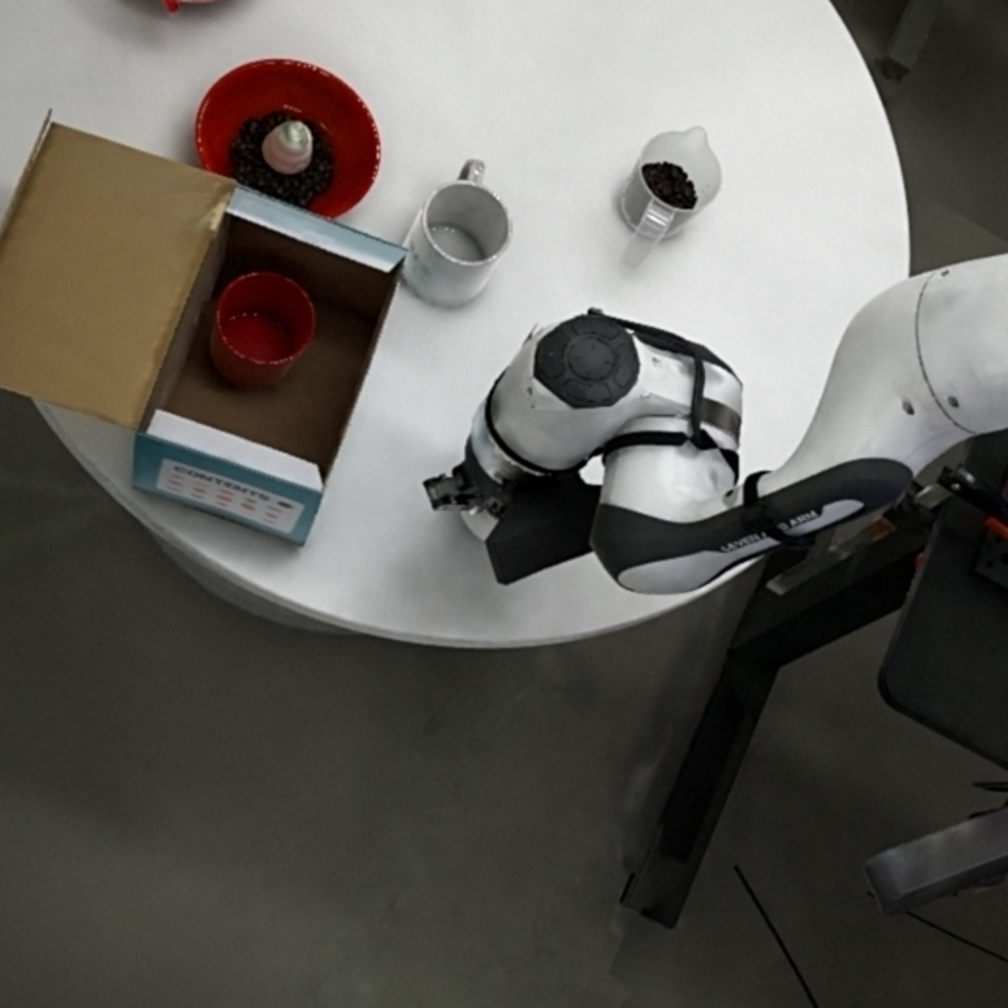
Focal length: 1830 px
Please estimate the real-world length of the white mug located at x=457, y=261, taking its longest visible dimension.
0.4 ft
checking depth order, the red bowl located at x=354, y=162 or the cardboard box located at x=112, y=269 nearer the camera?
the cardboard box
How wide does the white mug located at x=457, y=261 measure?
0.3 ft
What's the depth to the clear measuring cup located at x=636, y=198?
5.7 ft
How far does the camera sit from the white mug located at x=457, y=261?
5.3 ft
